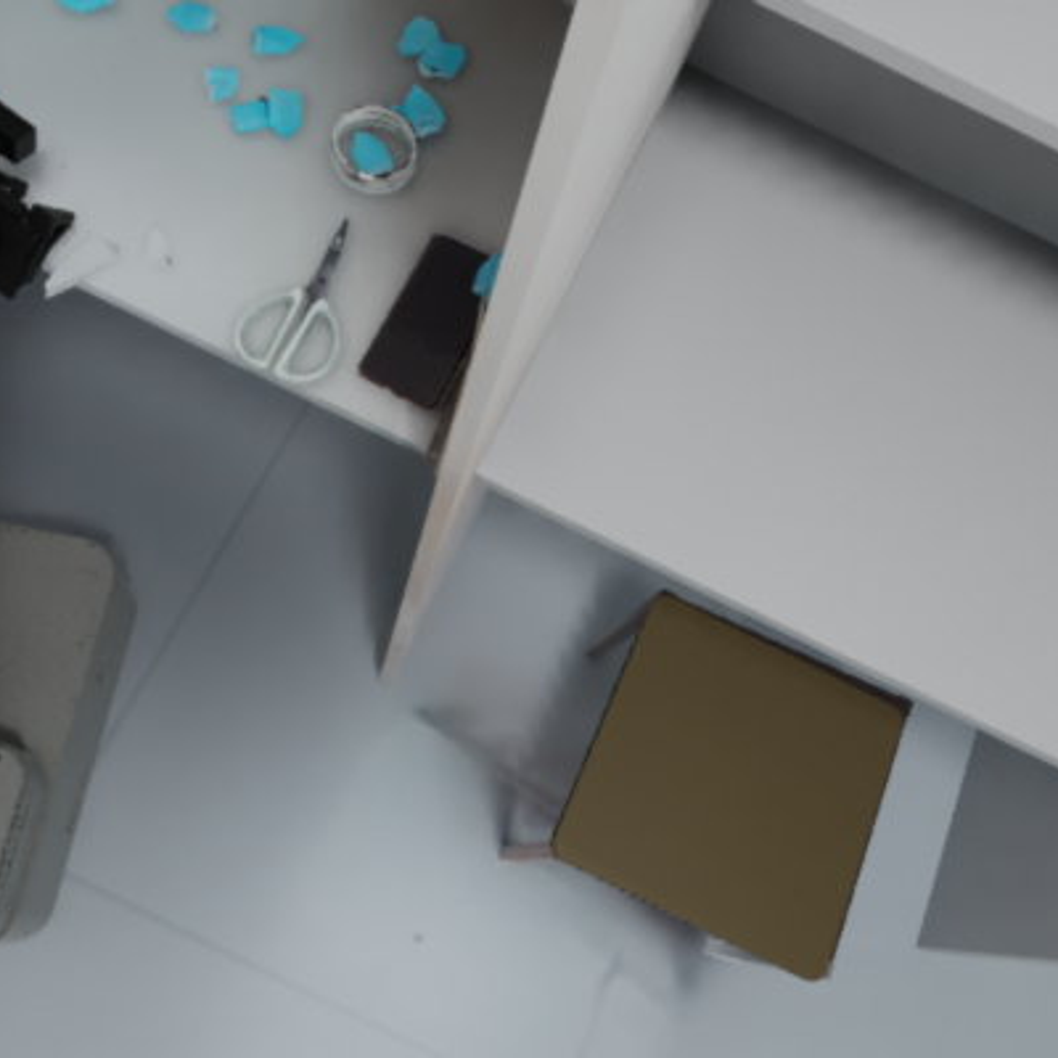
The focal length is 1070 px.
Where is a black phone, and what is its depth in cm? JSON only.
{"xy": [416, 358], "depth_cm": 98.1}
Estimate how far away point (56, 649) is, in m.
1.32
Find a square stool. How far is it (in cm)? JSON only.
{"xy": [744, 831], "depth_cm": 127.3}
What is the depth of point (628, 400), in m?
1.01
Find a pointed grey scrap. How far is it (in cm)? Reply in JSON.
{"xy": [85, 260], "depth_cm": 97.0}
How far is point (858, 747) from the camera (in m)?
1.33
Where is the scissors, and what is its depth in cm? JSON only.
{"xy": [313, 305], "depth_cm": 98.2}
